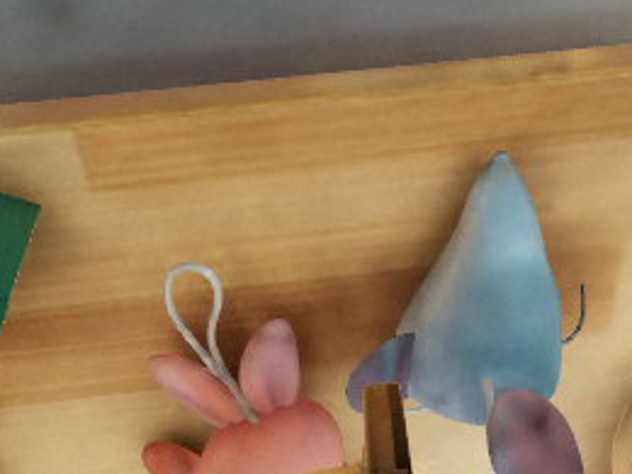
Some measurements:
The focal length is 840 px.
Question: How far does the camera sit from the salmon pink plush toy at column 283, row 446, in centimeters? Answer in JSON.
Answer: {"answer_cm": 19.1}

Question: Of point column 40, row 470 and the light blue plush toy at column 487, row 370, which one is farther from the camera? Answer in JSON.
Answer: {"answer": "point column 40, row 470"}

Question: Which is at a greater distance from the camera, point column 429, row 168 or point column 625, row 6? Answer in JSON.
Answer: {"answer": "point column 625, row 6"}

Question: How far is the salmon pink plush toy at column 283, row 446 located from point column 96, row 20, in centimeters? Answer in JSON.
Answer: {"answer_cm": 12.5}

Question: Compute the norm of the vector from point column 429, row 168 to the light blue plush toy at column 487, row 370. (Unit: centimeters) Answer in JSON.
Answer: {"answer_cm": 4.4}

Question: From the camera, how far is point column 96, row 20, in centimeters? Answer in JSON.
Answer: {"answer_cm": 23.4}

Question: Which object, point column 548, row 319 or point column 611, row 424, has more distance to the camera? Answer in JSON.
Answer: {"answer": "point column 611, row 424"}

Question: What's the distance from my viewpoint to point column 256, row 317, in centimeters? Answer in JSON.
Answer: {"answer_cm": 20.3}

